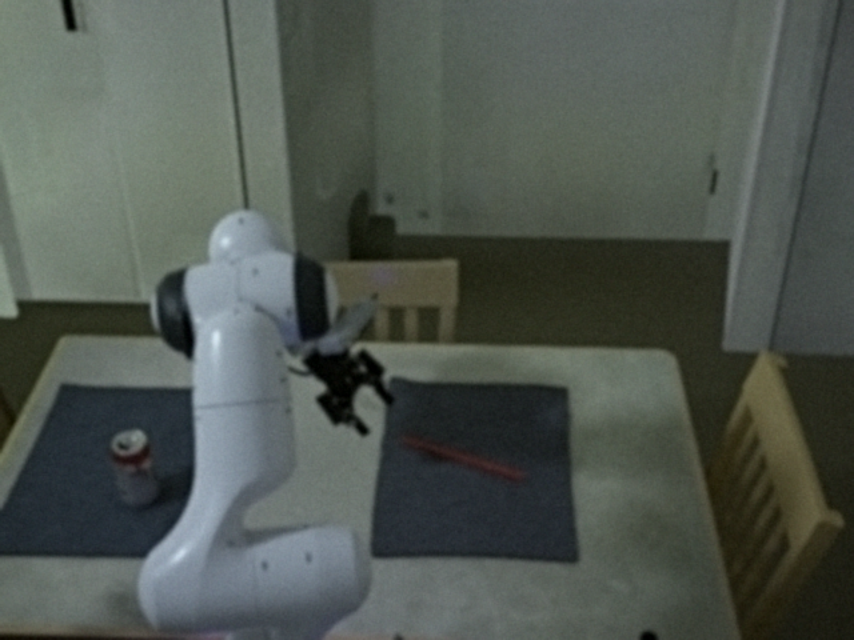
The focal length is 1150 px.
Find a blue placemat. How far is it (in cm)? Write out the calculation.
Position in the image: (416, 479)
Edge pixels: (379, 467), (570, 472)
Size in the image = sqrt((570 - 379)^2 + (472 - 467)^2) = 191 px
Real size: about 32.7 cm
Distance from the camera = focal length * real size / size in the image = 1150 * 32.7 / 191 = 196.9 cm
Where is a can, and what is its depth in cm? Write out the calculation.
Position in the image: (139, 482)
Edge pixels: (126, 432), (143, 506)
Size in the image = sqrt((143 - 126)^2 + (506 - 432)^2) = 76 px
Real size: about 12.6 cm
Distance from the camera = focal length * real size / size in the image = 1150 * 12.6 / 76 = 190.7 cm
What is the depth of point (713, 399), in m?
3.329
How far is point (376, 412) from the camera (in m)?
2.099
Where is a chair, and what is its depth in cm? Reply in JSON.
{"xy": [814, 535], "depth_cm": 169.3}
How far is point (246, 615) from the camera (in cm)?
123.5
